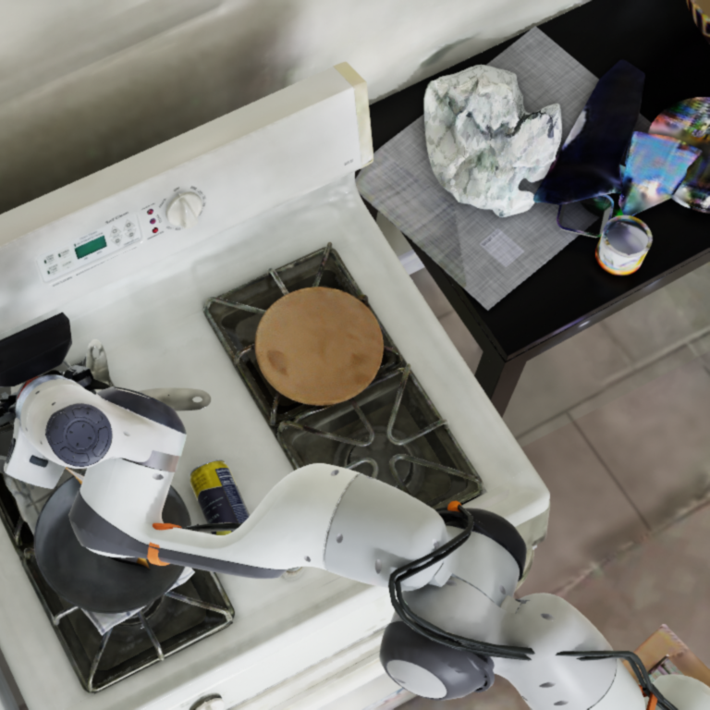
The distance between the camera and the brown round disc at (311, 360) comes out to 2.2 m.
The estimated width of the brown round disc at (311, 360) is 0.2 m.
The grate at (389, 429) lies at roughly 2.2 m from the camera.
